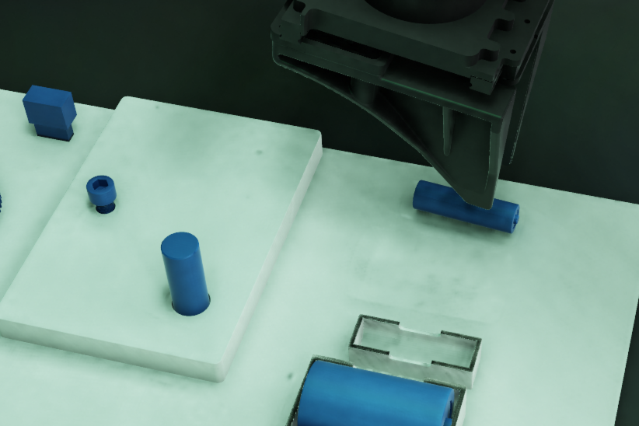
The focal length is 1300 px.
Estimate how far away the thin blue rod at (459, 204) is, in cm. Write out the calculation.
Real size ~ 5.1 cm
Opposite edges: (414, 193), (518, 220)
Apparent size = sqrt((518 - 414)**2 + (220 - 193)**2) = 107 px
Distance from the camera = focal length * real size / apparent size = 1300 * 5.1 / 107 = 62.0 cm
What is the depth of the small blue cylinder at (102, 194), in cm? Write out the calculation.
Real size ~ 1.8 cm
Opposite edges: (97, 175), (107, 213)
Apparent size = sqrt((107 - 97)**2 + (213 - 175)**2) = 39 px
Distance from the camera = focal length * real size / apparent size = 1300 * 1.8 / 39 = 60.0 cm
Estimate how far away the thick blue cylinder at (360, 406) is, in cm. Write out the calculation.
Real size ~ 6.1 cm
Opposite edges: (300, 394), (450, 425)
Apparent size = sqrt((450 - 300)**2 + (425 - 394)**2) = 153 px
Distance from the camera = focal length * real size / apparent size = 1300 * 6.1 / 153 = 51.8 cm
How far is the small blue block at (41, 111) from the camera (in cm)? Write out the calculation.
Real size ~ 2.4 cm
Opposite edges: (24, 108), (75, 117)
Apparent size = sqrt((75 - 24)**2 + (117 - 108)**2) = 52 px
Distance from the camera = focal length * real size / apparent size = 1300 * 2.4 / 52 = 60.0 cm
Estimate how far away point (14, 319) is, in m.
0.57
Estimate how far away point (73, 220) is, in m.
0.60
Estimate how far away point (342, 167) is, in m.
0.65
